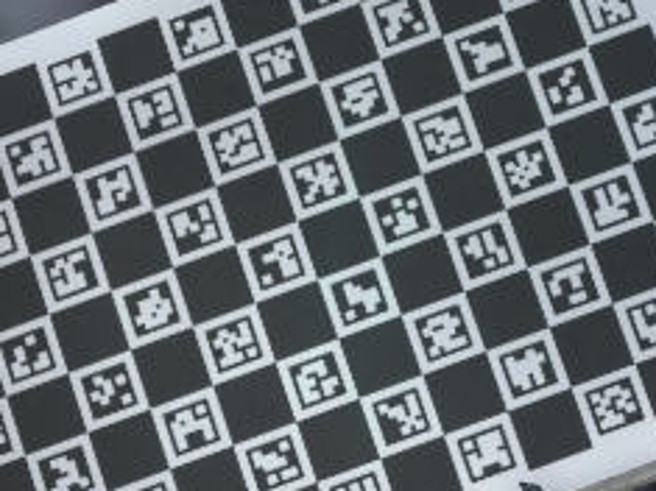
| sensor-to-spot at (467,82) distance | 1.4 meters |
| the spot at (82,436) depth | 1.4 meters |
| viewer distance to the spot at (635,196) | 1.4 meters |
